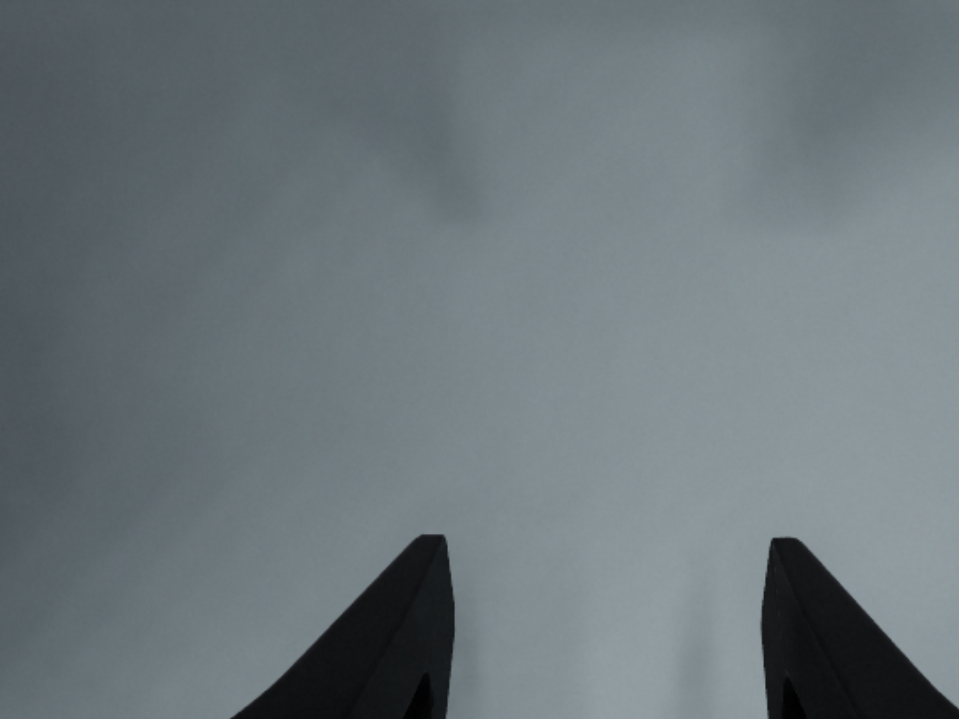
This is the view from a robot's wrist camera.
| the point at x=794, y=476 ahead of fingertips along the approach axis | 3.8 centimeters |
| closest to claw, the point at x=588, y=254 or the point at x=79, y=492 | The point at x=588, y=254 |
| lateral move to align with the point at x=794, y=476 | Right 2.9 centimeters |
